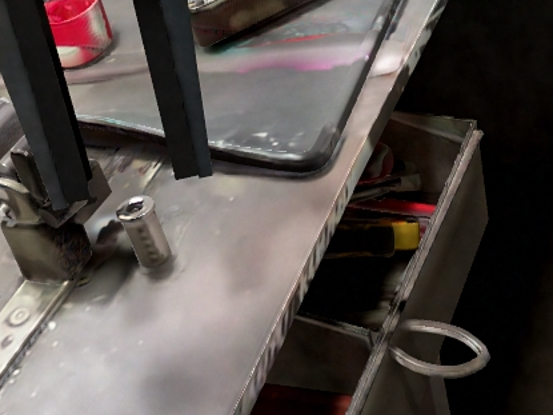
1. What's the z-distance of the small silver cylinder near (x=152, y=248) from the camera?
It's roughly 352 millimeters from the lens.
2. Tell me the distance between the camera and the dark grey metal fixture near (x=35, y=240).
Roughly 346 millimeters.
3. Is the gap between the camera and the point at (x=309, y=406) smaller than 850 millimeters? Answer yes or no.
yes
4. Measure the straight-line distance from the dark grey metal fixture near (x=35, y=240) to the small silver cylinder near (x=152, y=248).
The distance is about 46 millimeters.
